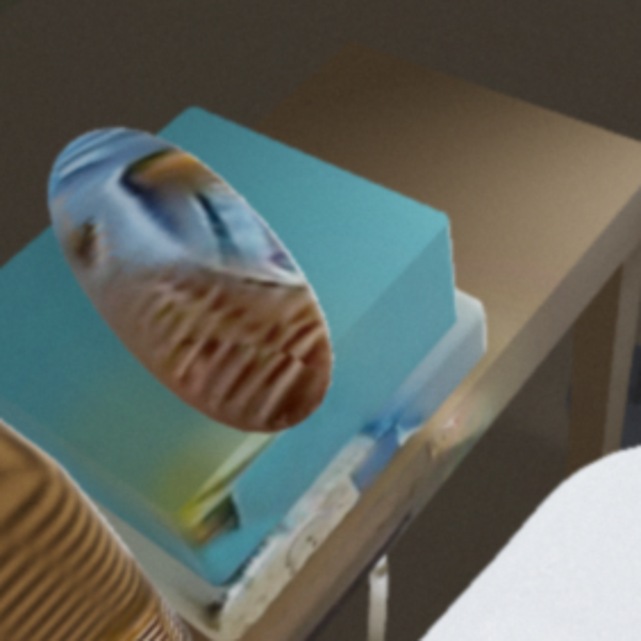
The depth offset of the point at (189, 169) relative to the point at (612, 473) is -28.7 centimetres.
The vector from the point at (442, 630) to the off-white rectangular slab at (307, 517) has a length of 34.0 centimetres.
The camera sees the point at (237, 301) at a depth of 72.9 centimetres.
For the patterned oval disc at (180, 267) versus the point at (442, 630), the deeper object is the point at (442, 630).
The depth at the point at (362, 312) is 76.1 centimetres.
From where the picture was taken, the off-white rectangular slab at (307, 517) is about 80.1 centimetres away.
